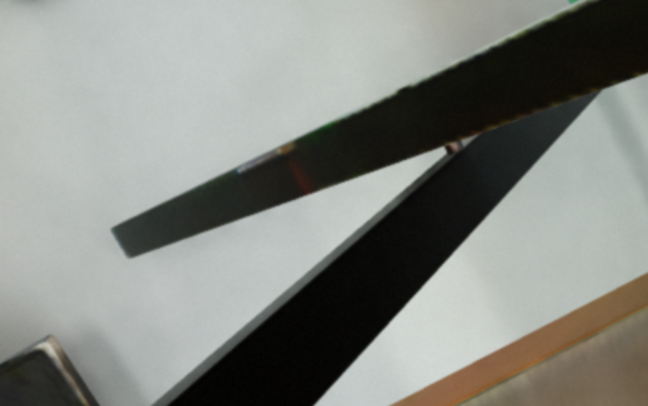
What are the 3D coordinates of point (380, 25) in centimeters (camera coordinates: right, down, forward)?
(4.8, -14.7, 83.8)

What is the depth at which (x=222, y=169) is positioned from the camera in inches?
34.13

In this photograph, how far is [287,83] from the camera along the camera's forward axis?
0.85 metres

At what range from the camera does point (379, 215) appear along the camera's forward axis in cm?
38.3

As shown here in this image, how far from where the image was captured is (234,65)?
33.57 inches

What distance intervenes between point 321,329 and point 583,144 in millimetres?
571

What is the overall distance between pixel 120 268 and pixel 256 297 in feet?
0.40

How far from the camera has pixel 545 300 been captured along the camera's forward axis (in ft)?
2.83

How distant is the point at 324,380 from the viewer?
313 millimetres

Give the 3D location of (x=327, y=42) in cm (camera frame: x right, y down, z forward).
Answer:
(0.4, -13.4, 84.4)

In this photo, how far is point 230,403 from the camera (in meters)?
0.28

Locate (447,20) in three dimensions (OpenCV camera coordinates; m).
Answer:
(0.103, -0.152, 0.833)

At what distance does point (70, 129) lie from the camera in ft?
2.86

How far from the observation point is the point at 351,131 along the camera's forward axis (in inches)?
19.15
